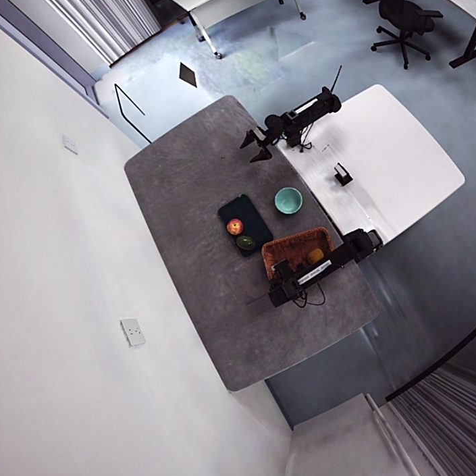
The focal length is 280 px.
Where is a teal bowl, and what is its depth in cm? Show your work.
Location: (291, 202)
Opposite edges: (274, 200), (301, 200)
Size in the image = 301 − 274 = 27 px
Physical size ≈ 12.0 cm
Distance from the camera = focal length × physical size / size in the image = 280 × 12.0 / 27 = 124.4 cm
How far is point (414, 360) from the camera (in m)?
1.538
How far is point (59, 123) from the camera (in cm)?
105.4
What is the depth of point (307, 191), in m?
1.227
